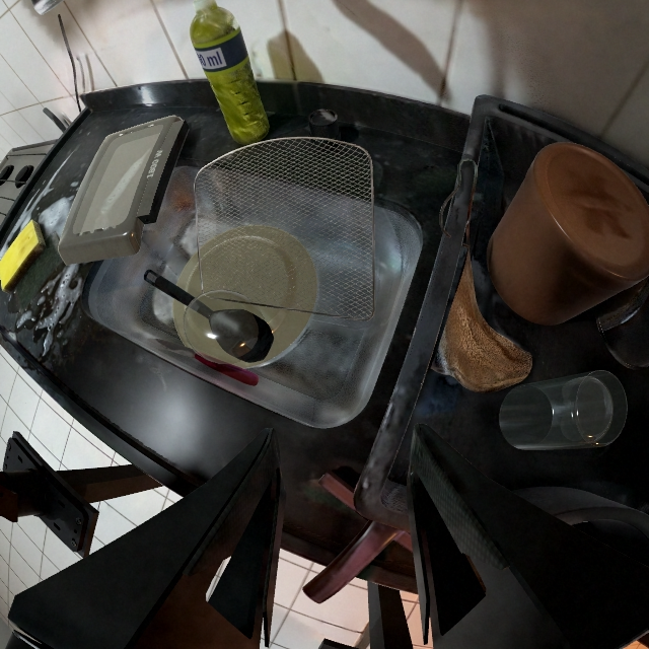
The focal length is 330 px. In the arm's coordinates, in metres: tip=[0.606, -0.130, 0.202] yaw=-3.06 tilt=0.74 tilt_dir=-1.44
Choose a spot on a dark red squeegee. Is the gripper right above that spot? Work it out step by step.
Dark red squeegee: pixel (338, 578)
Where the gripper would land: (352, 429)
Gap right in the image ≈ -0.015 m
Gap up in the image ≈ -0.141 m
Image right, in the arm's axes = (cos(yaw), sin(yaw)) = (cos(-3.06), sin(-3.06)) = (-0.997, -0.082)
Image up, in the arm's axes = (-sin(yaw), cos(yaw)) = (0.082, -0.997)
Move = gap right × image right + gap up × image up = -0.015 × (-0.997, -0.082) + (-0.141) × (0.082, -0.997) = (0.003, 0.142) m
Goal = tip + move = (0.606, -0.130) + (0.003, 0.142) = (0.609, 0.012) m
Length of the move = √(0.003² + 0.142²) = 0.142 m
Lined up (within 0.02 m)? 0.142 ≥ 0.02, so no
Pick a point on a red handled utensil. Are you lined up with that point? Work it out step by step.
Red handled utensil: pixel (238, 373)
Where the gripper would land: (352, 429)
Gap right in the image ≈ -0.151 m
Gap up in the image ≈ 0.074 m
Image right, in the arm's axes = (cos(yaw), sin(yaw)) = (cos(-3.06), sin(-3.06)) = (-0.997, -0.082)
Image up, in the arm's axes = (-sin(yaw), cos(yaw)) = (0.082, -0.997)
Move = gap right × image right + gap up × image up = -0.151 × (-0.997, -0.082) + 0.074 × (0.082, -0.997) = (0.157, -0.061) m
Goal = tip + move = (0.606, -0.130) + (0.157, -0.061) = (0.763, -0.191) m
Length of the move = √(0.157² + (-0.061)²) = 0.168 m
Lined up (within 0.02 m)? 0.168 ≥ 0.02, so no
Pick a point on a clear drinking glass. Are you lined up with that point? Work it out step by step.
Clear drinking glass: pixel (533, 412)
Where the gripper would land: (352, 429)
Gap right in the image ≈ 0.138 m
Gap up in the image ≈ 0.002 m
Image right, in the arm's axes = (cos(yaw), sin(yaw)) = (cos(-3.06), sin(-3.06)) = (-0.997, -0.082)
Image up, in the arm's axes = (-sin(yaw), cos(yaw)) = (0.082, -0.997)
Move = gap right × image right + gap up × image up = 0.138 × (-0.997, -0.082) + 0.002 × (0.082, -0.997) = (-0.137, -0.013) m
Goal = tip + move = (0.606, -0.130) + (-0.137, -0.013) = (0.469, -0.143) m
Length of the move = √((-0.137)² + (-0.013)²) = 0.138 m
Lined up (within 0.02 m)? 0.138 ≥ 0.02, so no
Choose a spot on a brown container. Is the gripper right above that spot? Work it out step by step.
Brown container: pixel (588, 217)
Where the gripper would land: (352, 429)
Gap right in the image ≈ 0.183 m
Gap up in the image ≈ 0.130 m
Image right, in the arm's axes = (cos(yaw), sin(yaw)) = (cos(-3.06), sin(-3.06)) = (-0.997, -0.082)
Image up, in the arm's axes = (-sin(yaw), cos(yaw)) = (0.082, -0.997)
Move = gap right × image right + gap up × image up = 0.183 × (-0.997, -0.082) + 0.130 × (0.082, -0.997) = (-0.172, -0.145) m
Goal = tip + move = (0.606, -0.130) + (-0.172, -0.145) = (0.434, -0.275) m
Length of the move = √((-0.172)² + (-0.145)²) = 0.225 m
Lined up (within 0.02 m)? 0.225 ≥ 0.02, so no
